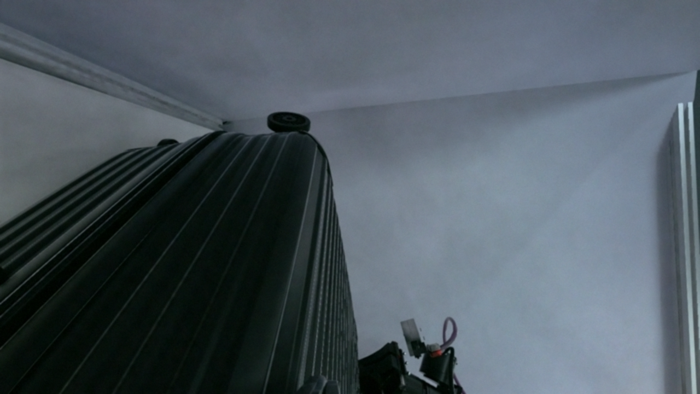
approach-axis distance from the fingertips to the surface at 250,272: 1.4 inches
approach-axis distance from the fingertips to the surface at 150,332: 0.3 inches
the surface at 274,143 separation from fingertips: 7.8 inches
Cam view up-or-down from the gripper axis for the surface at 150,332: Up
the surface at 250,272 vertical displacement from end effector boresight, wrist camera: Up 0.7 inches
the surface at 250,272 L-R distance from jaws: Left 1.4 inches
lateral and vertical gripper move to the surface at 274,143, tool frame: Left 2.3 inches and up 1.8 inches
